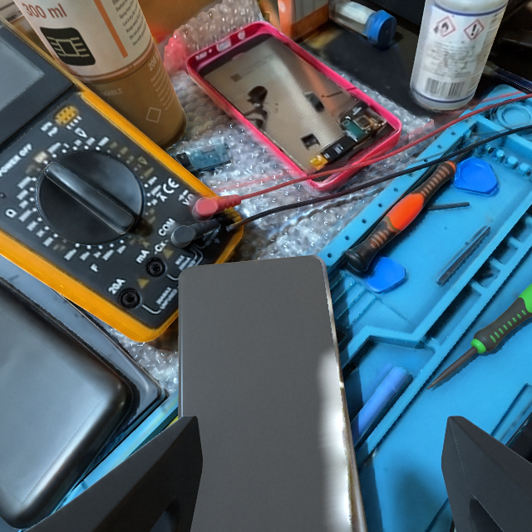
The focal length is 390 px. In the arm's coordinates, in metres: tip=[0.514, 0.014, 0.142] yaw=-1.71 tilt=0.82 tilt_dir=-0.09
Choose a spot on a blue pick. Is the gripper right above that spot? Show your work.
Blue pick: at (391, 274)
Where the gripper would land: (326, 448)
Gap right in the image ≈ 0.037 m
Gap up in the image ≈ 0.089 m
Image right, in the arm's axes = (cos(yaw), sin(yaw)) = (cos(-1.71), sin(-1.71)) = (-0.139, -0.990)
Image up, in the arm's axes = (-sin(yaw), cos(yaw)) = (0.990, -0.139)
Move = gap right * image right + gap up * image up = 0.037 * (-0.139, -0.990) + 0.089 * (0.990, -0.139) = (0.083, -0.049) m
New position = tip + move = (0.514, 0.014) + (0.083, -0.049) = (0.597, -0.035) m
Length of the move = sqrt(0.083^2 + (-0.049)^2) = 0.096 m
Lined up (within 0.02 m)? 0.096 >= 0.02, so no
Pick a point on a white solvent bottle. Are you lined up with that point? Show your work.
White solvent bottle: at (444, 71)
Where the gripper would land: (326, 448)
Gap right in the image ≈ 0.079 m
Gap up in the image ≈ 0.221 m
Image right, in the arm's axes = (cos(yaw), sin(yaw)) = (cos(-1.71), sin(-1.71)) = (-0.139, -0.990)
Image up, in the arm's axes = (-sin(yaw), cos(yaw)) = (0.990, -0.139)
Move = gap right * image right + gap up * image up = 0.079 * (-0.139, -0.990) + 0.221 * (0.990, -0.139) = (0.208, -0.109) m
New position = tip + move = (0.514, 0.014) + (0.208, -0.109) = (0.722, -0.095) m
Length of the move = sqrt(0.208^2 + (-0.109)^2) = 0.235 m
Lined up (within 0.02 m)? 0.235 >= 0.02, so no
